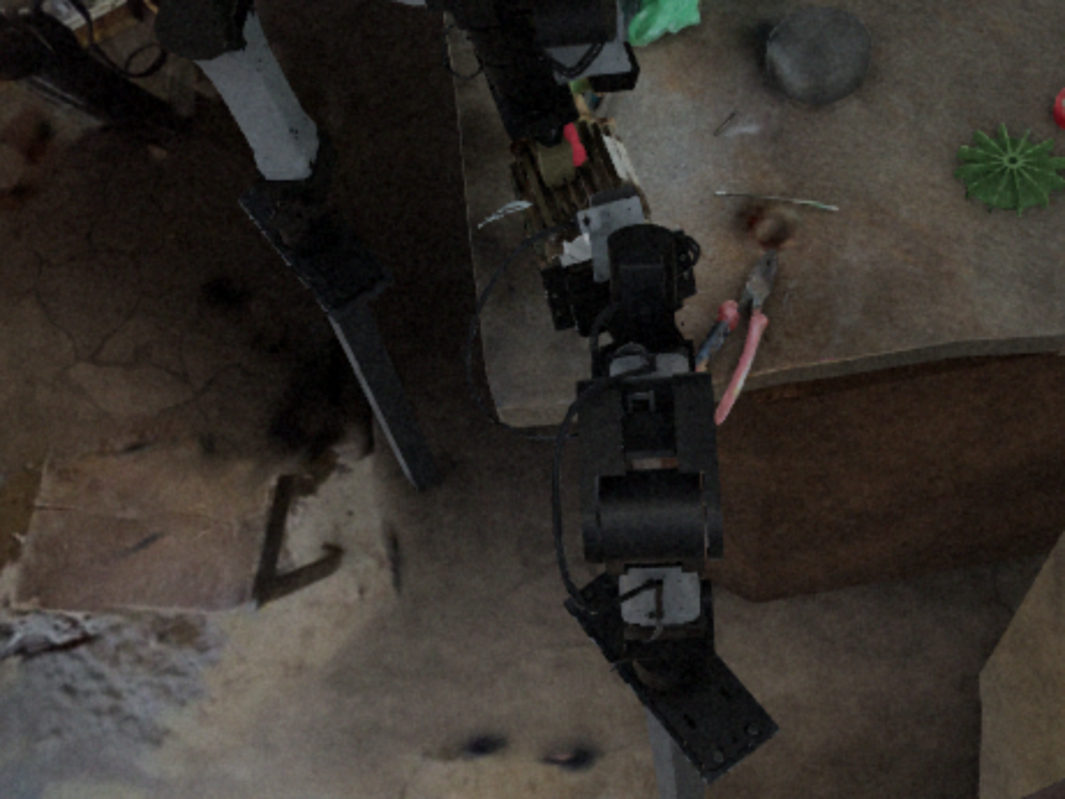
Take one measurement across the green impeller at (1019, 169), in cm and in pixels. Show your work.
Real size ≈ 9.6 cm
Edge pixels: (963, 165), (1055, 173)
Size in the image = √((1055 - 963)² + (173 - 165)²) = 92 px
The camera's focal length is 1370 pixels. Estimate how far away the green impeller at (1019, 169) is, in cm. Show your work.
Depth = focal length × real size / size in the image = 1370 × 9.6 / 92 = 143.0 cm
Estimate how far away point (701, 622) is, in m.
1.10
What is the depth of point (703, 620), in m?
1.11
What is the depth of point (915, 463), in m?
1.57
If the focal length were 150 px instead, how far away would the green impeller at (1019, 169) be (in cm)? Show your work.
Depth = focal length × real size / size in the image = 150 × 9.6 / 92 = 15.7 cm
